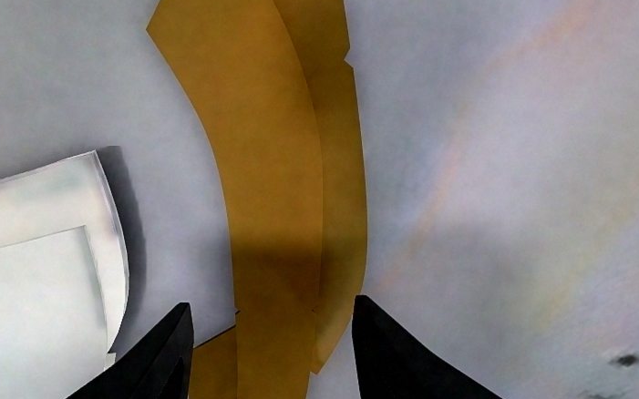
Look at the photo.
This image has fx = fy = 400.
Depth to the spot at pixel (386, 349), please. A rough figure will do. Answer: roughly 9 cm
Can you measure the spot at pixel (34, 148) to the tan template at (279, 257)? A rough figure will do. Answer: roughly 8 cm
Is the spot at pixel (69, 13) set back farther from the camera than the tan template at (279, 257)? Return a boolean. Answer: false
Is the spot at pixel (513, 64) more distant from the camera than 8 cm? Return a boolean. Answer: true
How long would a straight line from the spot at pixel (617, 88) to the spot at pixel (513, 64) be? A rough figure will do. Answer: roughly 3 cm
